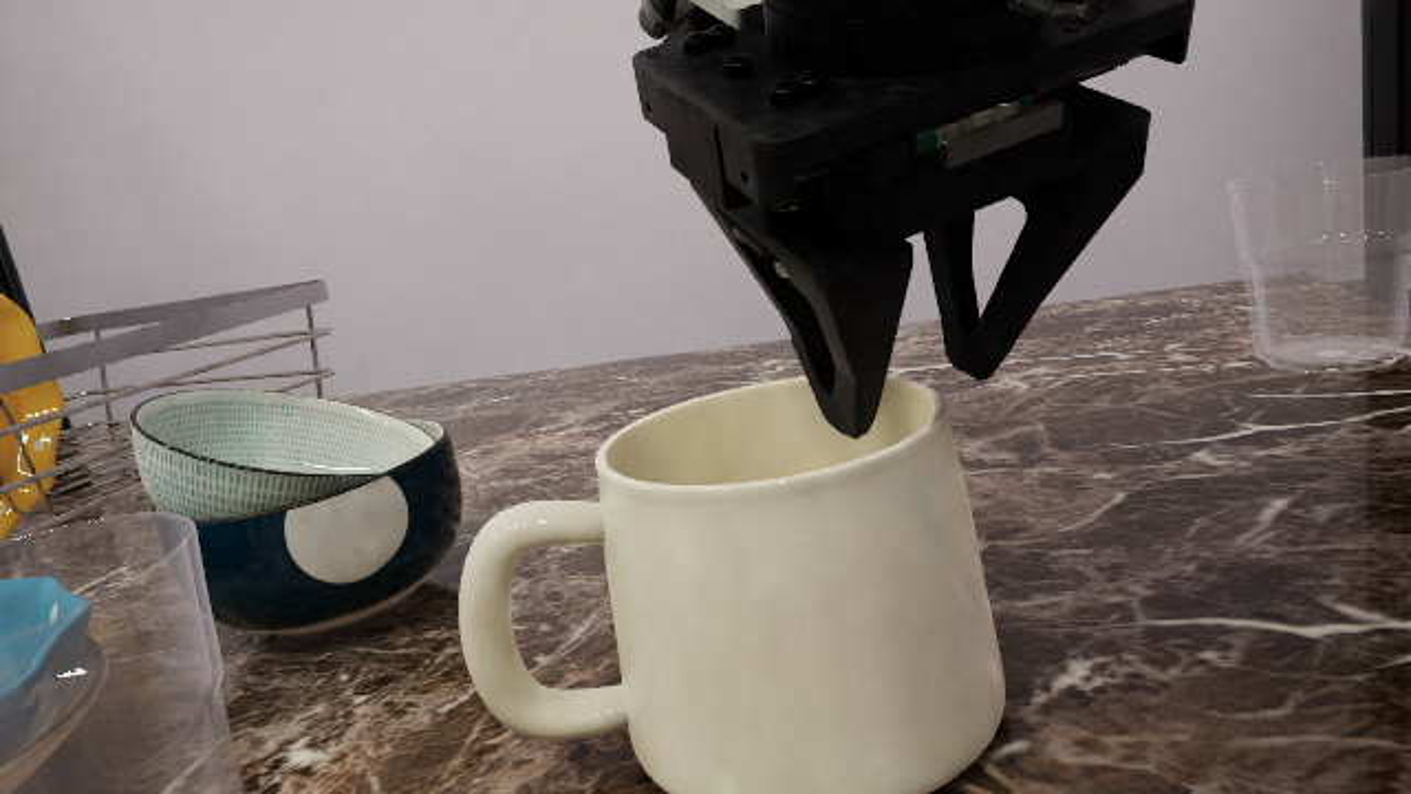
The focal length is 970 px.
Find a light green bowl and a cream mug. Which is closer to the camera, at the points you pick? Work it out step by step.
Light green bowl: pixel (287, 437), depth ≈ 43.0 cm
Cream mug: pixel (838, 620), depth ≈ 21.0 cm
Comparison: 21.0 < 43.0
Answer: cream mug
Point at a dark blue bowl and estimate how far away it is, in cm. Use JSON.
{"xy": [364, 543], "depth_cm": 34.8}
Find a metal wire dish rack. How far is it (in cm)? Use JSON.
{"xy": [181, 327], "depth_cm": 56.6}
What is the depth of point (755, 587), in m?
0.210
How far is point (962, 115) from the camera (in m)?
0.182
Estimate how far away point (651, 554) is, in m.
0.221
